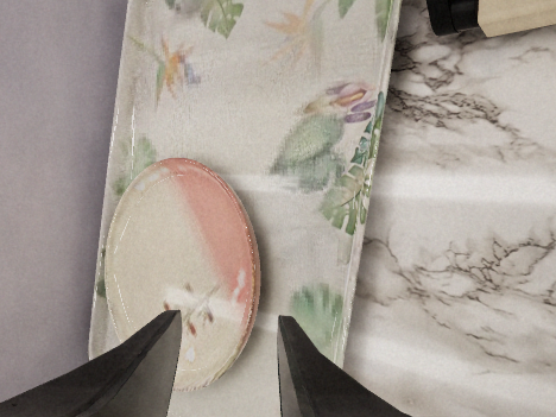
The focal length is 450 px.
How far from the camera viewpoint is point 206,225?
396 mm

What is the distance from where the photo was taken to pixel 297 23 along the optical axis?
35.7cm

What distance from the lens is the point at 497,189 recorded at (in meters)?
0.267

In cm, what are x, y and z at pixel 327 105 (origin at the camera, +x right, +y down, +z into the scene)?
(3.6, -7.6, 33.6)

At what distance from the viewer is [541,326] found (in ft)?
0.819

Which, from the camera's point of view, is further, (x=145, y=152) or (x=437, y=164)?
(x=145, y=152)

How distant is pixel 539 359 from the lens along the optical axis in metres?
0.249

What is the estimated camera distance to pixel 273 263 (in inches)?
14.11

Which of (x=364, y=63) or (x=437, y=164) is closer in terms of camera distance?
(x=437, y=164)

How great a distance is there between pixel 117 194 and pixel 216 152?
146 millimetres

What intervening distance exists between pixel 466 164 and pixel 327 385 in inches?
8.94

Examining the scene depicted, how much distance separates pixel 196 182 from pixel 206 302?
0.351ft

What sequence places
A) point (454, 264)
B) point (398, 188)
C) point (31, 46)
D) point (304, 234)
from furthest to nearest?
point (31, 46) > point (304, 234) > point (398, 188) > point (454, 264)

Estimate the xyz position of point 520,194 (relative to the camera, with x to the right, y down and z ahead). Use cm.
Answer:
(13.7, -0.8, 26.0)

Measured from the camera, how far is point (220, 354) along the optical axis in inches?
14.84

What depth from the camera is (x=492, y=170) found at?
10.61 inches

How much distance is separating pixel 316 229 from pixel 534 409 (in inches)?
6.68
